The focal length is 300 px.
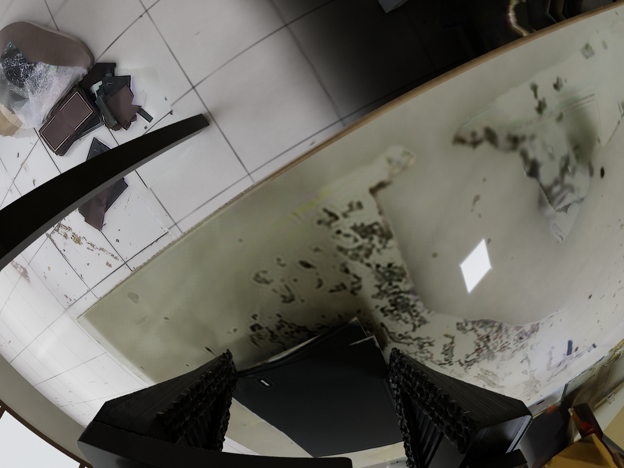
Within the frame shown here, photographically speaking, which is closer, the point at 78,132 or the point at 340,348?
the point at 340,348

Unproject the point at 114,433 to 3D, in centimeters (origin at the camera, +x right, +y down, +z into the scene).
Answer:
(-5.0, 5.0, 5.3)

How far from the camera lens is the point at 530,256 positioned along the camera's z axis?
0.12 meters

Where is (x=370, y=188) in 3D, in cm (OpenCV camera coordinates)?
(2.0, -1.6, 10.3)

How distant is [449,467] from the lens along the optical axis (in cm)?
6.7

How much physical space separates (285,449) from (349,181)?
0.732 feet

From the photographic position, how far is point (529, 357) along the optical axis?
0.498ft

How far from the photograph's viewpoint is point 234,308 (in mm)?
129

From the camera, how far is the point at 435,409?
81 millimetres

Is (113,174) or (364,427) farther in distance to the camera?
(113,174)

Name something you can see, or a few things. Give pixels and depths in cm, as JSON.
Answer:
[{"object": "clear plastic bag", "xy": [19, 84], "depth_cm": 51.1}, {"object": "black rectangular panels", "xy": [321, 394], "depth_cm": 14.2}]

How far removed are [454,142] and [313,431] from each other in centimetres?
17.7

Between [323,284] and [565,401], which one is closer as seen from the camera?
[323,284]

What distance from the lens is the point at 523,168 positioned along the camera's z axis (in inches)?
3.82

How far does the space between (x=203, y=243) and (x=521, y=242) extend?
13.7 cm

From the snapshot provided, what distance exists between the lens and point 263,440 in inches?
7.74

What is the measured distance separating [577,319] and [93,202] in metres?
1.20

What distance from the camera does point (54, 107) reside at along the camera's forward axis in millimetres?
684
